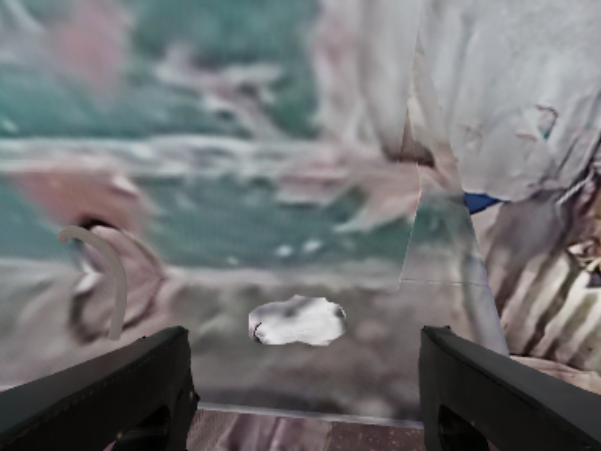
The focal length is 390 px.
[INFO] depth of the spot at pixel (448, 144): 186 millimetres
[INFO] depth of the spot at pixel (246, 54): 82 millimetres
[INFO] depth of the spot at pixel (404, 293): 128 millimetres
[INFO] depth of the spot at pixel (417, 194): 97 millimetres
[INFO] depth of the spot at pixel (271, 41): 79 millimetres
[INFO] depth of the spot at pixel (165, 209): 110 millimetres
